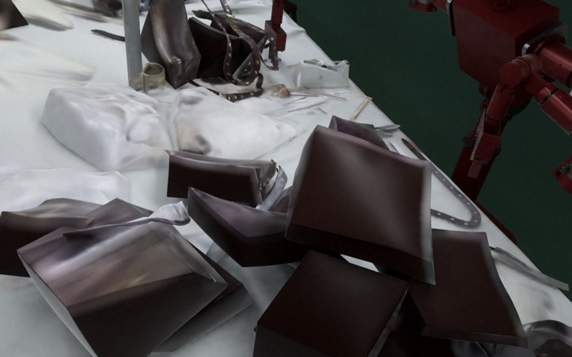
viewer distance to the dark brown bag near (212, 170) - 143cm
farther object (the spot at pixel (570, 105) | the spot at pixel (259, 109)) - the spot at pixel (259, 109)
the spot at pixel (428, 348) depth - 111cm
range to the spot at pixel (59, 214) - 103cm
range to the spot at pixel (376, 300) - 99cm
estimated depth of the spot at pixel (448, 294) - 108cm
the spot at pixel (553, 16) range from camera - 156cm
